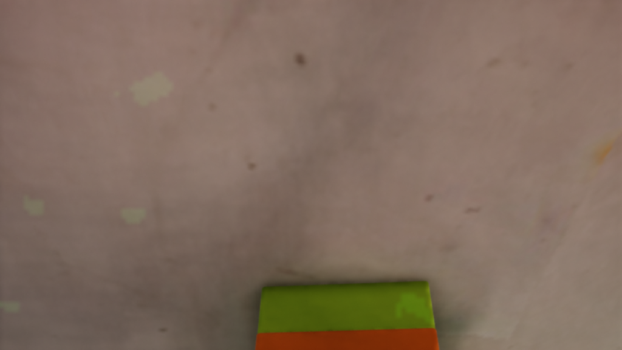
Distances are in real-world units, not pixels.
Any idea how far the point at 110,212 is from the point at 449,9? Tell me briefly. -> approx 6.2 centimetres
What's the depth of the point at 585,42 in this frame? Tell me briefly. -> It's 7.4 centimetres away.
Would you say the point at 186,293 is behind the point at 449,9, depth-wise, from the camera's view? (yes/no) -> Yes
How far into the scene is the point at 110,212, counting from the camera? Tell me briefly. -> The point at 110,212 sits about 9.5 centimetres away.
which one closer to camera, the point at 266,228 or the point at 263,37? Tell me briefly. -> The point at 263,37, by the look of it.
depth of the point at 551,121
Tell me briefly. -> Close to 8.2 centimetres.
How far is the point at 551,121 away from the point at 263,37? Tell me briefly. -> Looks like 4.2 centimetres.
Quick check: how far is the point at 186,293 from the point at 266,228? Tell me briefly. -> About 2.4 centimetres, straight-line.
